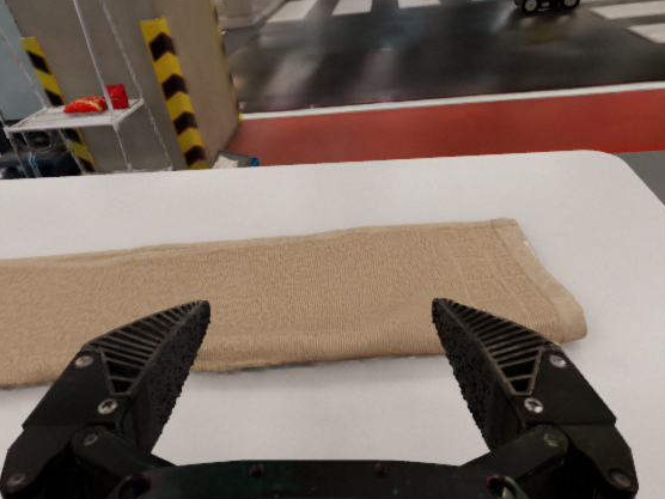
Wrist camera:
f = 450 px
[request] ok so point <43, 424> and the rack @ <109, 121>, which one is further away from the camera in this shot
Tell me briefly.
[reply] Farther: the rack @ <109, 121>
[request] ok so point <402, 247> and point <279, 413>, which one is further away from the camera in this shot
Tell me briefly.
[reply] Farther: point <402, 247>
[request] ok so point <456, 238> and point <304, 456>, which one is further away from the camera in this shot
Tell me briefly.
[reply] Farther: point <456, 238>
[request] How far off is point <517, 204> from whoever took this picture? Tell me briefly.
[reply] Looks like 0.481 metres.
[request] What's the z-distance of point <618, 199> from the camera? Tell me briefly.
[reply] Maybe 0.468 metres.
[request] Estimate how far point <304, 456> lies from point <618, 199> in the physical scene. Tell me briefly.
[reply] I'd say 0.407 metres.
